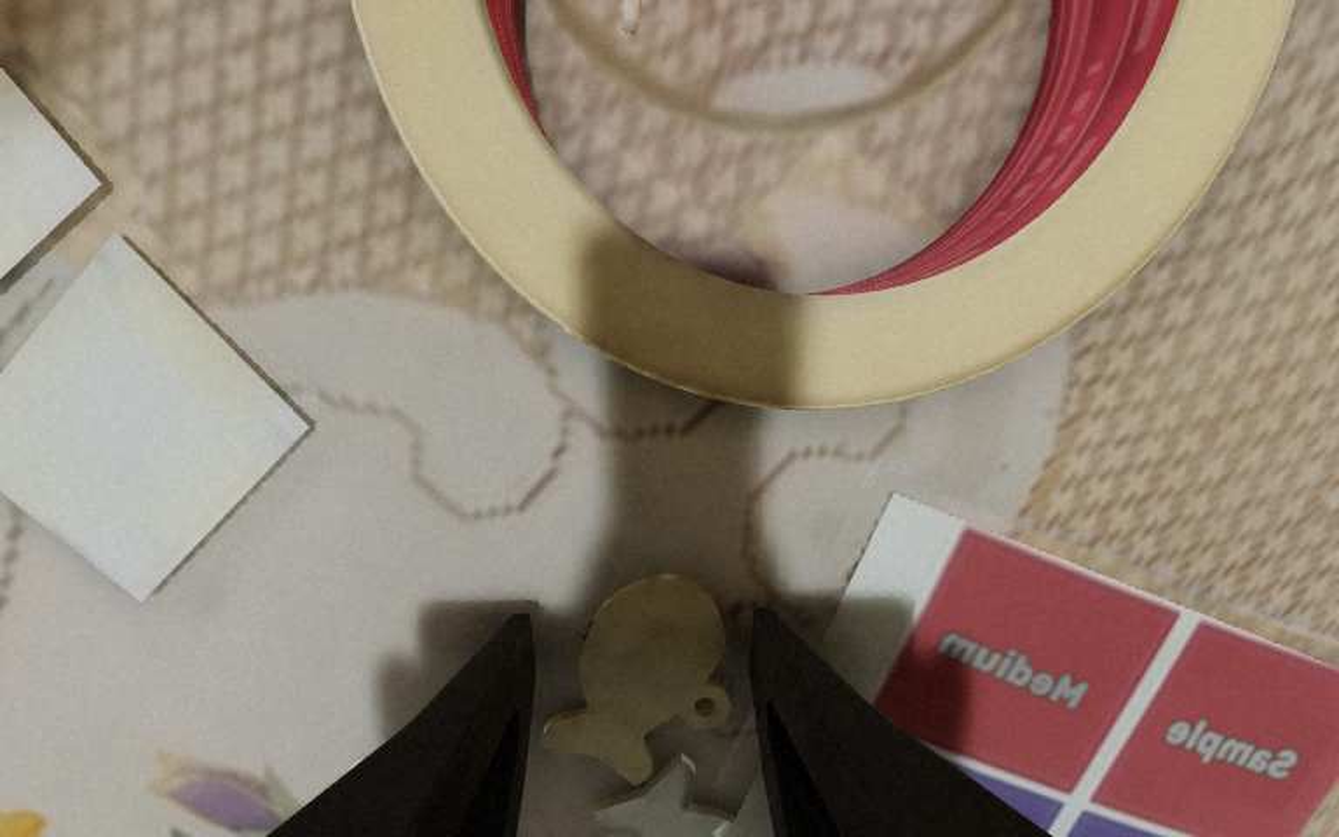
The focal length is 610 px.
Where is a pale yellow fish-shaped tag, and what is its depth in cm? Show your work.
Position in the image: (675, 654)
Endpoints: (582, 647), (729, 711)
Apparent size = sqrt((729 - 582)^2 + (711 - 647)^2) = 160 px
Real size ≈ 2.9 cm
Distance from the camera = focal length * real size / apparent size = 610 * 2.9 / 160 = 11.1 cm
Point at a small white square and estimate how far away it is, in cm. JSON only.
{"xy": [133, 489], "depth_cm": 9.9}
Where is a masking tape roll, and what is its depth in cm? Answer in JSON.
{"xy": [445, 86], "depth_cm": 6.8}
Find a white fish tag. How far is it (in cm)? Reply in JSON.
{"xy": [635, 809], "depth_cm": 11.5}
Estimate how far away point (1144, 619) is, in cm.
11.2
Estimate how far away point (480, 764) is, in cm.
7.4
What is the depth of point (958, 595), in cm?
11.0
